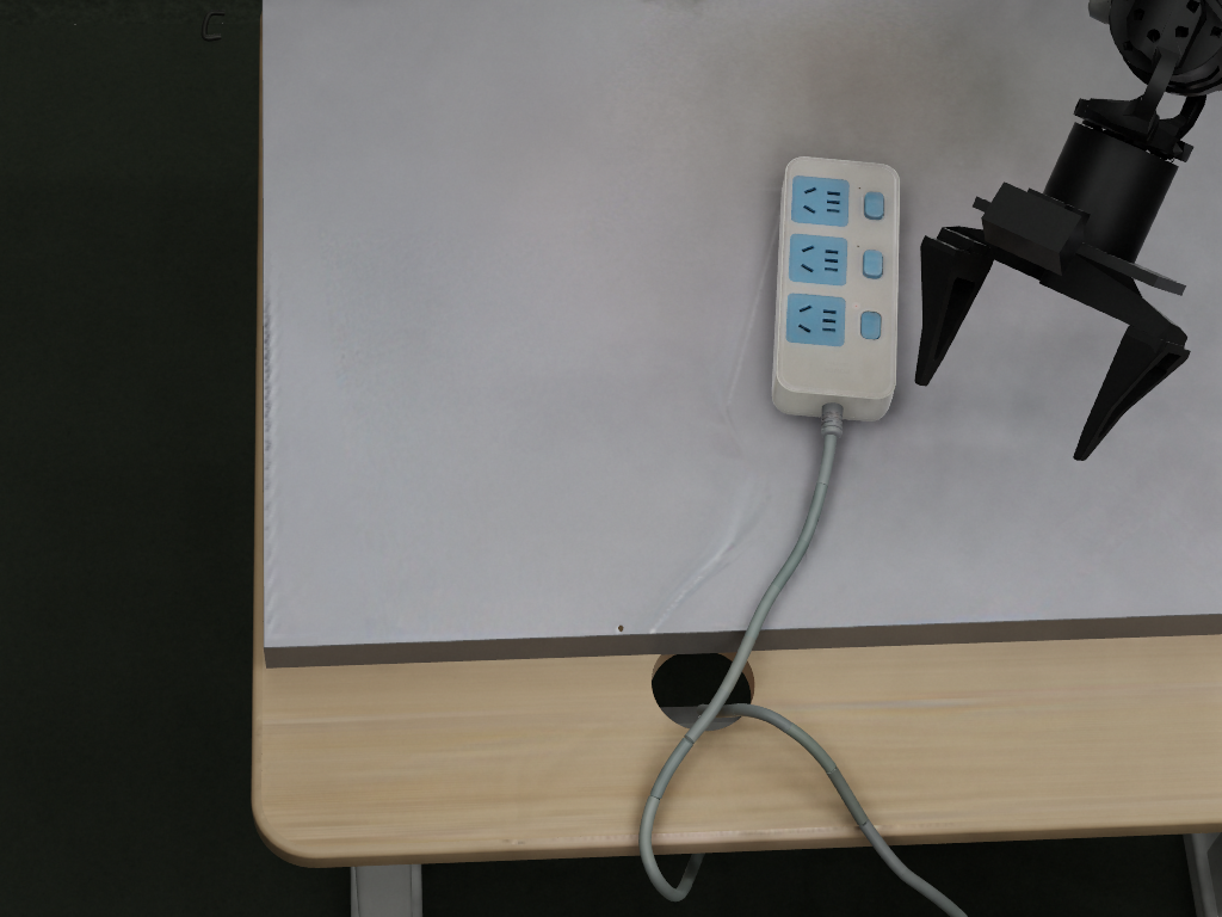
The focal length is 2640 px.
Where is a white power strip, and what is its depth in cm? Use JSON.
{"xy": [857, 328], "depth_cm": 155.0}
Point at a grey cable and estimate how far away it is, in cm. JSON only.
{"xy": [729, 708], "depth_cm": 145.6}
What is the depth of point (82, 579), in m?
2.215
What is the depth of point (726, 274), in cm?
160.0
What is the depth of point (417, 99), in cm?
165.0
